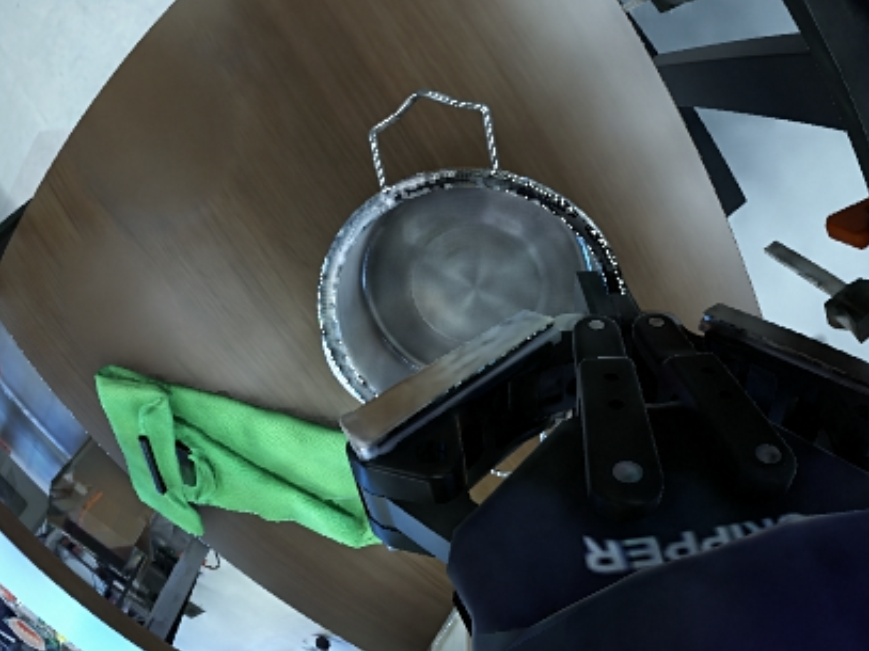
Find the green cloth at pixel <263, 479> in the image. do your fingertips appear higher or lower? higher
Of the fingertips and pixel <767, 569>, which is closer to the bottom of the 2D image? pixel <767, 569>
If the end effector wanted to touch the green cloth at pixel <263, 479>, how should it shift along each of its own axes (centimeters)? 18.4 cm left; 14.3 cm down; 3.9 cm forward
